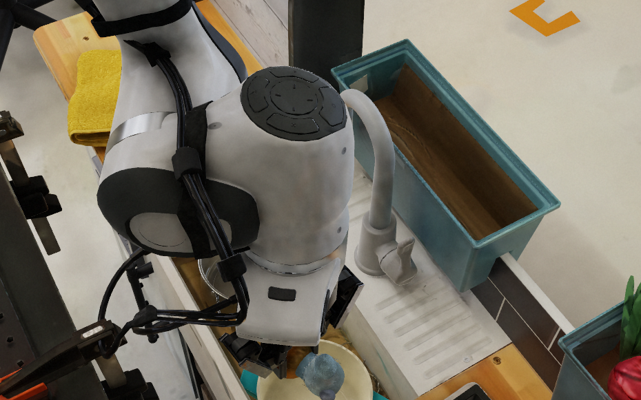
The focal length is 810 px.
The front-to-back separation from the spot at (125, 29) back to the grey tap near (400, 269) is 0.267 m.
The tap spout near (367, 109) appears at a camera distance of 0.755 m.
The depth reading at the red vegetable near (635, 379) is 0.652 m.
